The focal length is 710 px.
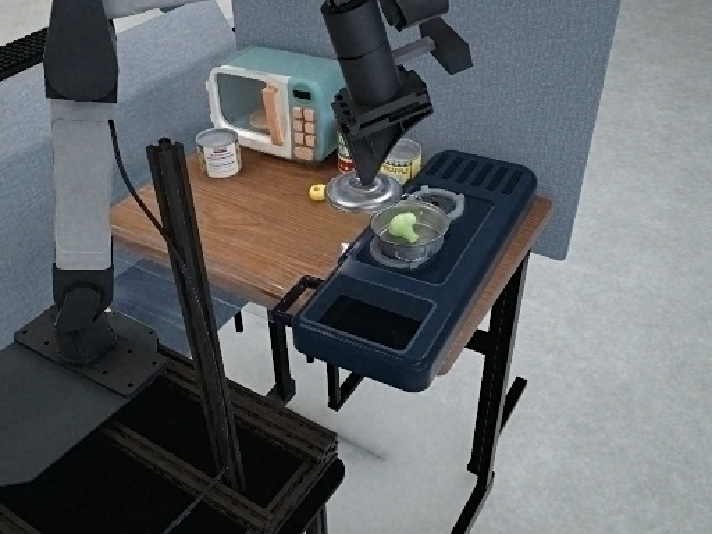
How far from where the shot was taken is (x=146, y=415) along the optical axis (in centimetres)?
86.7

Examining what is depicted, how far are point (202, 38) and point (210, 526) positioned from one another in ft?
3.32

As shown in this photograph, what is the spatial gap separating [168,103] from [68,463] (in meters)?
0.77

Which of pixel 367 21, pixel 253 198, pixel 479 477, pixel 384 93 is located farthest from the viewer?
pixel 479 477

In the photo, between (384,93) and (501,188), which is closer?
(384,93)

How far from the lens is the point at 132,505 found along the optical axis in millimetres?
768

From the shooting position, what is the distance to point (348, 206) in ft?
2.65

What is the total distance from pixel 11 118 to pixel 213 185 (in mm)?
340

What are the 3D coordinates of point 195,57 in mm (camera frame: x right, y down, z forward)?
(-316, -411, 1392)

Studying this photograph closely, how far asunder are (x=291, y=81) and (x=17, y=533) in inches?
27.69

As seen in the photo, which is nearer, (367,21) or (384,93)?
(367,21)

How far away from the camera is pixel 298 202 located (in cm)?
107.2

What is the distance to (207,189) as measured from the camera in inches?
43.46

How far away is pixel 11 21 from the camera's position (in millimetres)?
1815

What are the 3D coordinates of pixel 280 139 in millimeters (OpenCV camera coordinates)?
(-122, -205, 1141)

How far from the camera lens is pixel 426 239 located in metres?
0.90

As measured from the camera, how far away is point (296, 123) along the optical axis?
1.10 m
